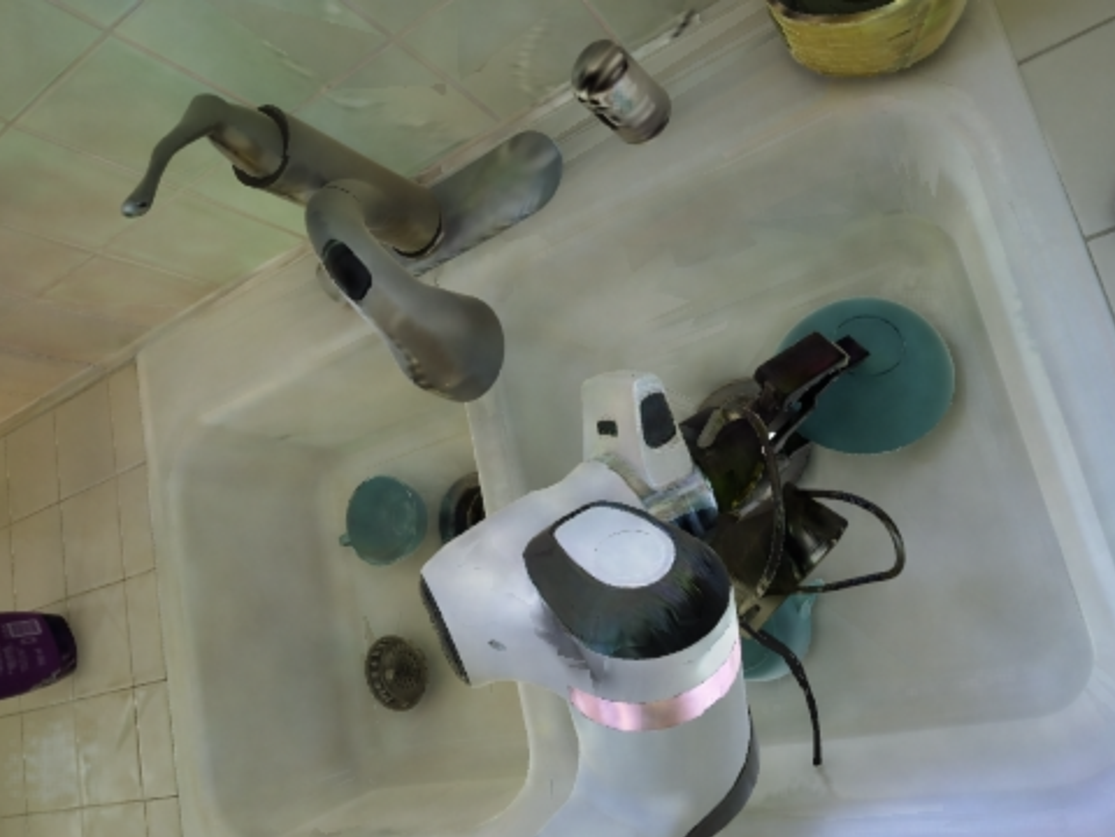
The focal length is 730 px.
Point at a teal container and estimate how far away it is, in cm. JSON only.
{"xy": [386, 512], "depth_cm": 86.1}
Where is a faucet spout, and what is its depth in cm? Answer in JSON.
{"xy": [454, 354], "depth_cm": 34.2}
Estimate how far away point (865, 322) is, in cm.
56.8
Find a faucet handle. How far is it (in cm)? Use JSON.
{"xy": [256, 156], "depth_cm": 44.0}
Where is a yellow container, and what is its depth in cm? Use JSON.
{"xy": [846, 47], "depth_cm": 40.7}
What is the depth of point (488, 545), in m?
0.395
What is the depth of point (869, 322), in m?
0.567
